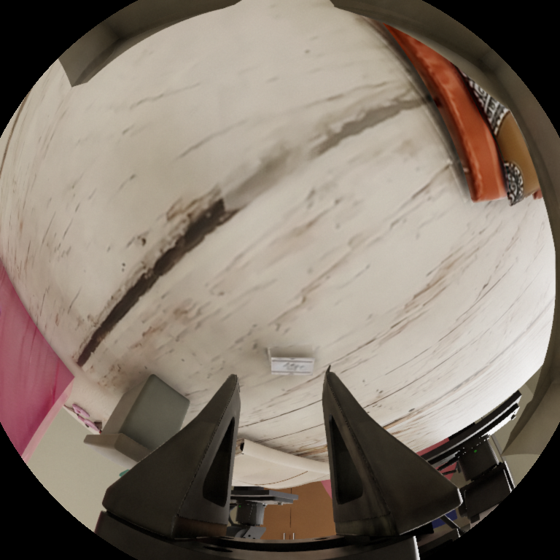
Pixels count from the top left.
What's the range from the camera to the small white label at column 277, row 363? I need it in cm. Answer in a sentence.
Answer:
The distance between the camera and the small white label at column 277, row 363 comes out to 10.3 centimetres.
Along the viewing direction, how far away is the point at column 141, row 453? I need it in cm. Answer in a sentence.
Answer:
From the lens, the point at column 141, row 453 is about 6.5 centimetres away.
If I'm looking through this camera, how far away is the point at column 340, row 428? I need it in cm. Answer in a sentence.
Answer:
The z-distance from the camera to the point at column 340, row 428 is 6.1 centimetres.
